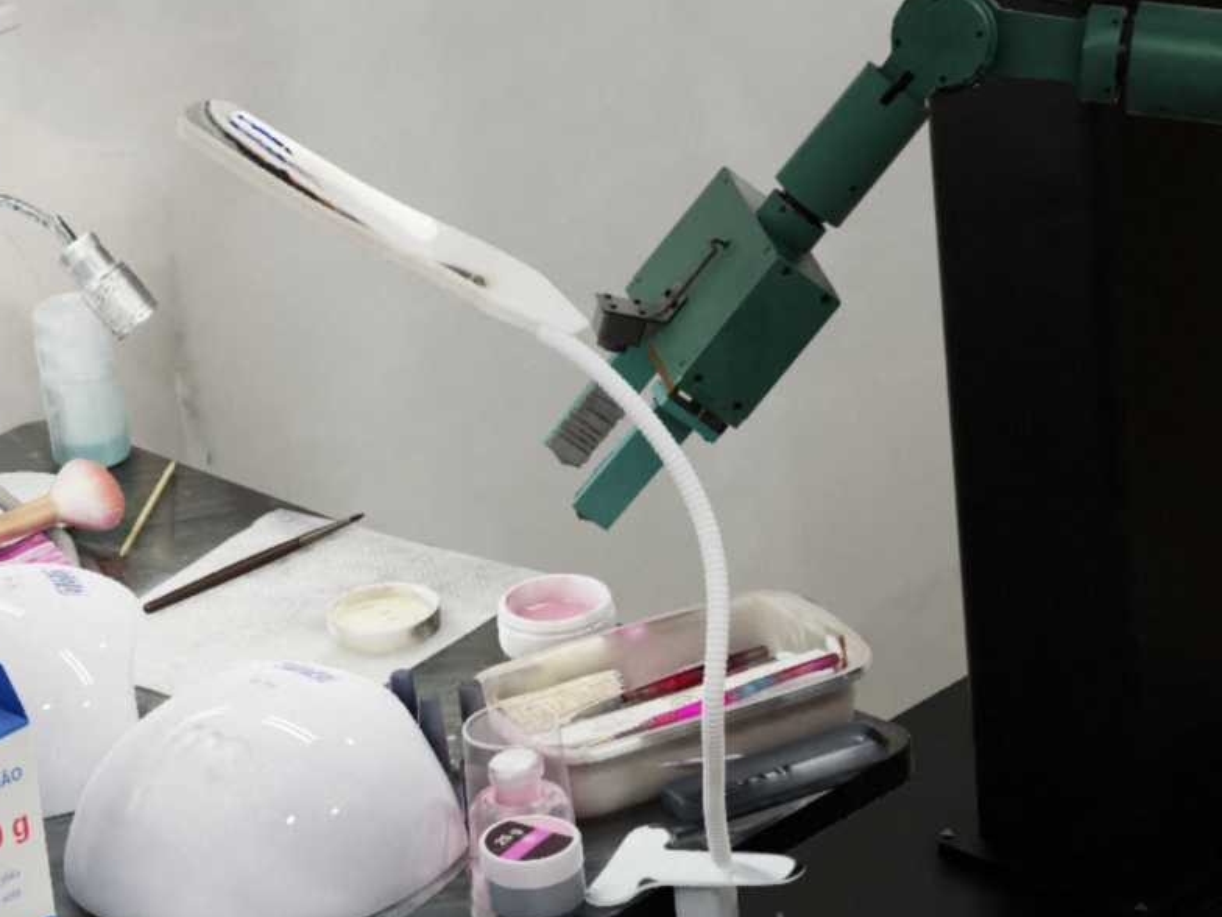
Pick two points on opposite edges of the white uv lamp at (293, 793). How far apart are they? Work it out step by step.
True span ≈ 19.5 cm
Edge pixels: (76, 902), (420, 730)
Span in the image = √((420 − 76)² + (902 − 730)²) = 385 px
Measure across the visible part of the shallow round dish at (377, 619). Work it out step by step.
True span ≈ 6.3 cm
Edge pixels: (329, 627), (441, 609)
Span in the image = √((441 − 329)² + (627 − 609)²) = 113 px
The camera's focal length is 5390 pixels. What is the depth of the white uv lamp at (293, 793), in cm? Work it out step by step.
Distance = focal length × true span ÷ span in the image = 5390 × 19.5 ÷ 385 = 273.0 cm
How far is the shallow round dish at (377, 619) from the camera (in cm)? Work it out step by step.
Distance = focal length × true span ÷ span in the image = 5390 × 6.3 ÷ 113 = 300.5 cm
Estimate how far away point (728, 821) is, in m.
2.75
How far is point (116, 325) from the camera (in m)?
3.06
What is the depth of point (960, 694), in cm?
363.0
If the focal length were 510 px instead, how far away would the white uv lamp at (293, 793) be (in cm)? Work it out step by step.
Distance = focal length × true span ÷ span in the image = 510 × 19.5 ÷ 385 = 25.8 cm
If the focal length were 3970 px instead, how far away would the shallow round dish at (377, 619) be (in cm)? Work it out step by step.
Distance = focal length × true span ÷ span in the image = 3970 × 6.3 ÷ 113 = 221.3 cm
